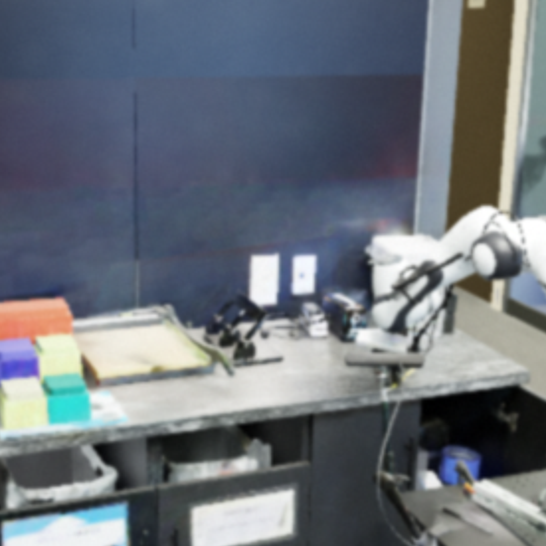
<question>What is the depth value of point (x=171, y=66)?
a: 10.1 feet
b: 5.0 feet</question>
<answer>a</answer>
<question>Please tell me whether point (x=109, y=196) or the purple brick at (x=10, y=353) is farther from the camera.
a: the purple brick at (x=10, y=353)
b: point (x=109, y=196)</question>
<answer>b</answer>
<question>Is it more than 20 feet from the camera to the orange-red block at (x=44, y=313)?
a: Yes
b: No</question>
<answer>b</answer>
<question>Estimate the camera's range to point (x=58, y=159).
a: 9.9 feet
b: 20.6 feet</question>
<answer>a</answer>
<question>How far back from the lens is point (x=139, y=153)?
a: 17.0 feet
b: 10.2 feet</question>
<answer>b</answer>
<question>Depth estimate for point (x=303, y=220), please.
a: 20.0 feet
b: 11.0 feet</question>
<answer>b</answer>
